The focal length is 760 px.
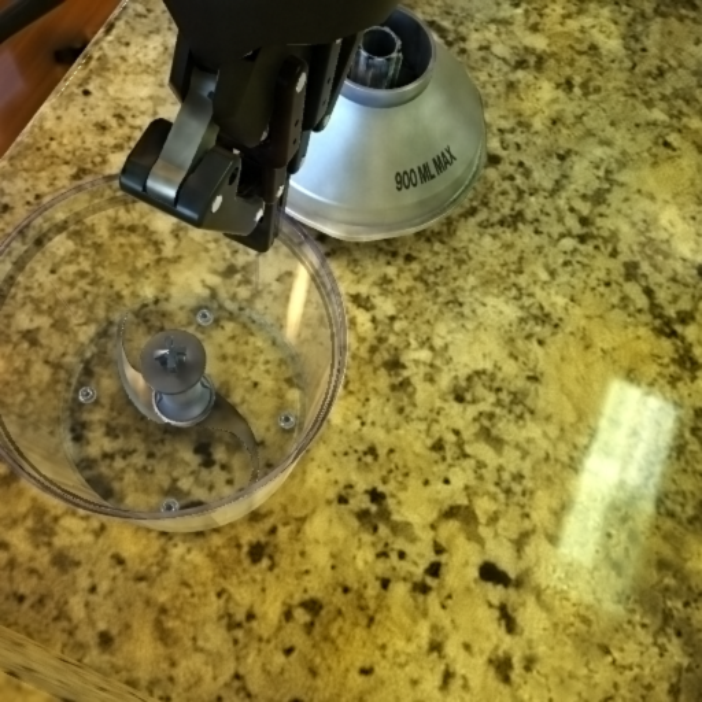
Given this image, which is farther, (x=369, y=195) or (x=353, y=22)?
(x=369, y=195)

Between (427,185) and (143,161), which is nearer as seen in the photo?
(143,161)

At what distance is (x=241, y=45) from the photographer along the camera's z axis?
7.46 inches

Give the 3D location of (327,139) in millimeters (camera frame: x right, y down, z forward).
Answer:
(-12, -102, 364)

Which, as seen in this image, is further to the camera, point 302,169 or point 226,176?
point 302,169

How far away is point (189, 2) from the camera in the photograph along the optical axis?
184 mm

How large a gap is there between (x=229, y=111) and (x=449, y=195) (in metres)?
0.206

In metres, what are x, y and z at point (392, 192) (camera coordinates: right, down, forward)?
(0.021, -0.078, 0.373)

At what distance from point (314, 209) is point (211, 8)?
19.9 centimetres

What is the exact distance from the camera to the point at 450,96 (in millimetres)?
379

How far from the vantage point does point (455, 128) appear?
382mm

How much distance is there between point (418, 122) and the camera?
365 millimetres

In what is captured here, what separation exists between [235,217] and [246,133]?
2.7 centimetres

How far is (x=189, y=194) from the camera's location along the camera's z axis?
0.684ft

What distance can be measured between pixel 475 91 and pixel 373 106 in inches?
3.18

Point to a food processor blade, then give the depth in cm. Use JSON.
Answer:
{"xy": [169, 353], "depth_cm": 29.1}

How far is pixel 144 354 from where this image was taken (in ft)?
0.994

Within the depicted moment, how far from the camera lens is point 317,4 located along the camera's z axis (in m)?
0.180
